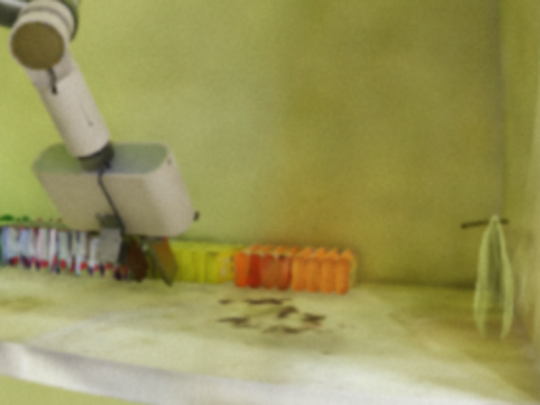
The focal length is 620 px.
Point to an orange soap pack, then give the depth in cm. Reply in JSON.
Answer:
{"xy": [339, 268], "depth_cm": 65.7}

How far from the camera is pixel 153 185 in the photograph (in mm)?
540

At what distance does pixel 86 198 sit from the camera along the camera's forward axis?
57.8 centimetres

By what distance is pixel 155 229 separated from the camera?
0.586 m

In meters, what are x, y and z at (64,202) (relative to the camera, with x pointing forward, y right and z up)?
(0.593, -0.204, -0.001)

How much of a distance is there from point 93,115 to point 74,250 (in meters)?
0.250

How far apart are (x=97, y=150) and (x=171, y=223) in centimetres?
9.8

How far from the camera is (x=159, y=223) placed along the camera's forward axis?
577 mm

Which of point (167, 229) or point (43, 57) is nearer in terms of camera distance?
point (43, 57)

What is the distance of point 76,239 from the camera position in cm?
71.6

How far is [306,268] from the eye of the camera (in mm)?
666

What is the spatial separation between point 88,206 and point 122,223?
0.040m

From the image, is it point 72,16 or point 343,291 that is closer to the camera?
point 72,16

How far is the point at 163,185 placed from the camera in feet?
1.788

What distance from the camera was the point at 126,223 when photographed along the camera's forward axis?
591mm

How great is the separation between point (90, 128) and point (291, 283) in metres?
0.288

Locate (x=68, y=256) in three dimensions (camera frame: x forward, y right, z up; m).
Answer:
(0.720, -0.243, -0.067)
